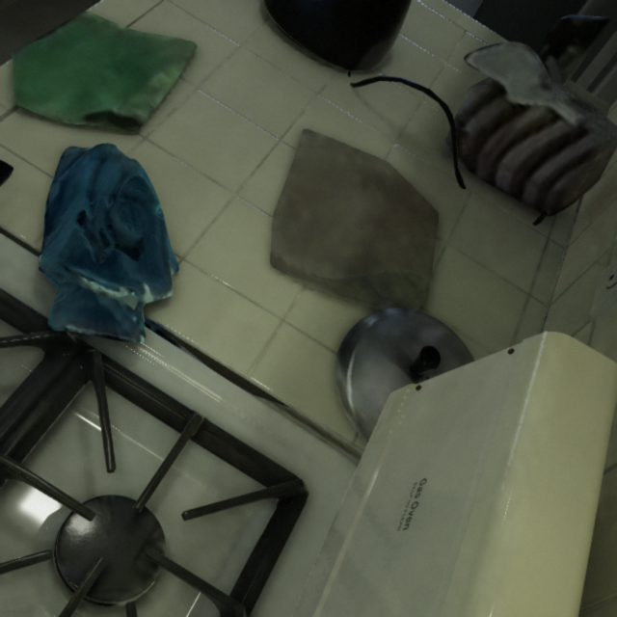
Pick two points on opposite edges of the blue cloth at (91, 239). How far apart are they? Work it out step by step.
Real span ≈ 11.3 cm
Edge pixels: (43, 233), (172, 249)
Span in the image = √((172 - 43)² + (249 - 233)²) = 130 px
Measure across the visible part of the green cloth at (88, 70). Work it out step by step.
Real span ≈ 15.6 cm
Edge pixels: (16, 50), (166, 93)
Span in the image = √((166 - 16)² + (93 - 50)²) = 156 px
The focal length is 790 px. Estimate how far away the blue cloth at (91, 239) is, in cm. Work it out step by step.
Depth = focal length × real span / span in the image = 790 × 11.3 / 130 = 68.7 cm
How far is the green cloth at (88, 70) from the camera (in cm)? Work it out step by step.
Depth = focal length × real span / span in the image = 790 × 15.6 / 156 = 79.0 cm
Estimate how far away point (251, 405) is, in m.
0.701
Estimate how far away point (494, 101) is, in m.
0.915
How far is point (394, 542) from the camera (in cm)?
46.6
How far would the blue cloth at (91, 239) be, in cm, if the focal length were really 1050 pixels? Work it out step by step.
Depth = focal length × real span / span in the image = 1050 × 11.3 / 130 = 91.3 cm
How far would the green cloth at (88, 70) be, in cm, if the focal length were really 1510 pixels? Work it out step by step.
Depth = focal length × real span / span in the image = 1510 × 15.6 / 156 = 151.0 cm
